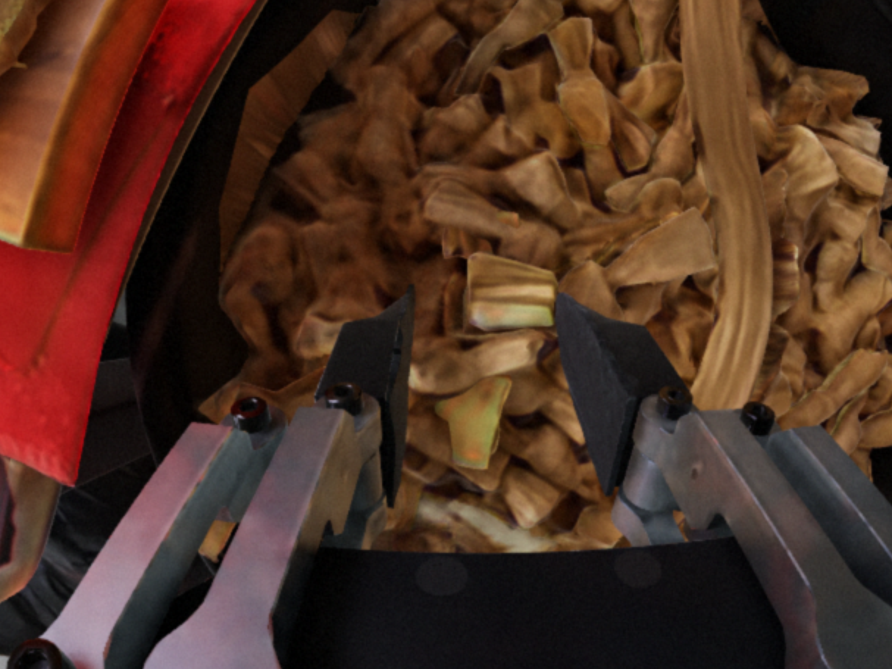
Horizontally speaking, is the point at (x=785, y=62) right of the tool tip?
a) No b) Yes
b) Yes
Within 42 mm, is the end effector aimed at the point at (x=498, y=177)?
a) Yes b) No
a) Yes
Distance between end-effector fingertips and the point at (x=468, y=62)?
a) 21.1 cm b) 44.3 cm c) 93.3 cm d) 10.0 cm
d) 10.0 cm
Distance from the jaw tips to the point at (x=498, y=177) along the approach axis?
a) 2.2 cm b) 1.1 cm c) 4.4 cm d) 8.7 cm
c) 4.4 cm
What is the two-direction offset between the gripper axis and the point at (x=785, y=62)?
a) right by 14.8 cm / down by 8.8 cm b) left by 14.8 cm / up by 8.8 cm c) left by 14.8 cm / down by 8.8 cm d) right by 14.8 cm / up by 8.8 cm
d) right by 14.8 cm / up by 8.8 cm
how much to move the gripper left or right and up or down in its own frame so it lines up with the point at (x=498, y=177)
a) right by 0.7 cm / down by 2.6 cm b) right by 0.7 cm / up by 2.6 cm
b) right by 0.7 cm / up by 2.6 cm
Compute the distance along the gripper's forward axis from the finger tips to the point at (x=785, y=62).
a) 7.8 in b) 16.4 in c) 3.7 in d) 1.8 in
c) 3.7 in
